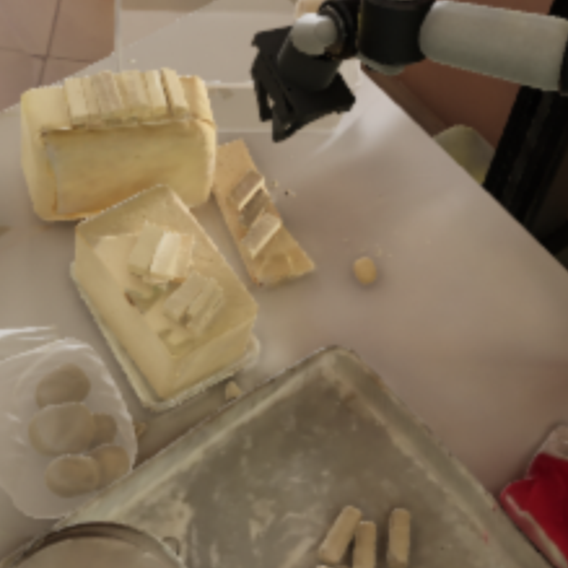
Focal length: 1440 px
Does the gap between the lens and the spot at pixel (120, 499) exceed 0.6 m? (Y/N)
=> Y
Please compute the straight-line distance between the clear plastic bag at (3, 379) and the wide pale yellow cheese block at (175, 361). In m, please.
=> 0.16 m
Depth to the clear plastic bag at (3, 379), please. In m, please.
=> 1.30 m
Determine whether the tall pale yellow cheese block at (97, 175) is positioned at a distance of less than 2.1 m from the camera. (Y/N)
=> Y
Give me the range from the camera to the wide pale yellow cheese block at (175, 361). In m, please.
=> 1.35 m
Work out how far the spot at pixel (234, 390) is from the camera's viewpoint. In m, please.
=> 1.42 m
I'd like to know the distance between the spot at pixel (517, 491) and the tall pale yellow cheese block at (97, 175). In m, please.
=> 0.51 m
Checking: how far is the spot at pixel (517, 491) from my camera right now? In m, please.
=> 1.35 m
